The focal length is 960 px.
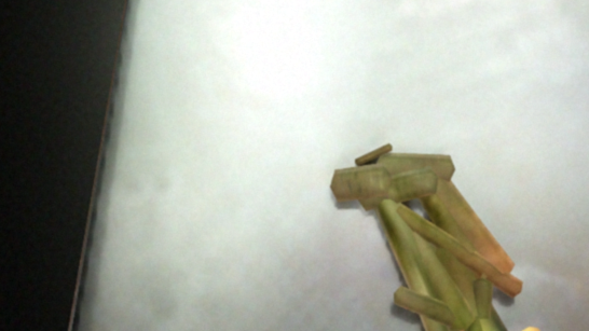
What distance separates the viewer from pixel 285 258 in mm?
159

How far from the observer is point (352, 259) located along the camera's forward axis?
15.9 cm

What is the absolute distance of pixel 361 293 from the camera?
0.158 metres

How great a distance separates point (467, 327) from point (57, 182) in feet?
0.228

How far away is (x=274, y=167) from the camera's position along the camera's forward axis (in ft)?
0.531

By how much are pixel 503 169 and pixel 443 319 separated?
1.09 inches

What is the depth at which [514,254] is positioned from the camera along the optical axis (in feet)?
0.519

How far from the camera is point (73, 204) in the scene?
156 mm

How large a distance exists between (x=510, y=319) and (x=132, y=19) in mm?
82

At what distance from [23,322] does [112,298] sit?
0.047ft

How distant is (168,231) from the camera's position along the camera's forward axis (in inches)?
6.31

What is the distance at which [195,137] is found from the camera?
0.535 feet

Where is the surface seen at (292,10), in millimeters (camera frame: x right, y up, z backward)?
(0, 27, -166)

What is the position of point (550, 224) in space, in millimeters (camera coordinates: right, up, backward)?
(43, -10, -159)

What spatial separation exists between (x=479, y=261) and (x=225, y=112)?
0.049 metres

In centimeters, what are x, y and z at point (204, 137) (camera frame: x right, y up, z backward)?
(-1.5, 0.5, -16.3)

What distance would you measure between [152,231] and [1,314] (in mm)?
27

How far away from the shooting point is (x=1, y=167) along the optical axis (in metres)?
0.158
